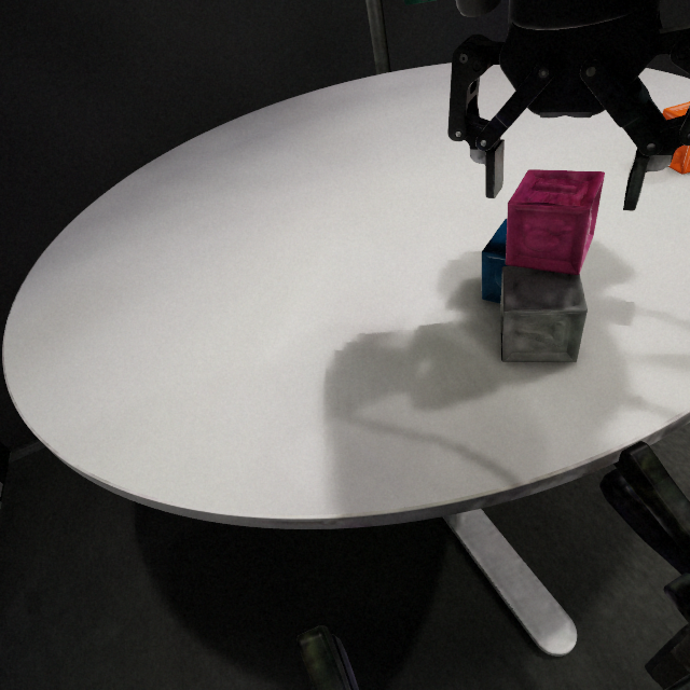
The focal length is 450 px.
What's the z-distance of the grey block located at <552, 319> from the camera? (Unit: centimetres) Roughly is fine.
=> roughly 32 centimeters
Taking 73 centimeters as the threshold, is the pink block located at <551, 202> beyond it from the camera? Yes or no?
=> no
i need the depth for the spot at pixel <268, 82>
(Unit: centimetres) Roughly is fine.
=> roughly 110 centimeters
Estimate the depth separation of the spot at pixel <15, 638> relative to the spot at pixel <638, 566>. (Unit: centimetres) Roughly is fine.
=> roughly 15 centimeters
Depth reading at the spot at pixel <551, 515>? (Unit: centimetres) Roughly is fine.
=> roughly 98 centimeters
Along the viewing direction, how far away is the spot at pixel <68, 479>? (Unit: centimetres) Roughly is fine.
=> roughly 133 centimeters
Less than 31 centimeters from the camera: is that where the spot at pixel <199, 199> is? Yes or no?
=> no
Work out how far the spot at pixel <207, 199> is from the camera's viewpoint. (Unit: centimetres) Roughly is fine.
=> roughly 71 centimeters
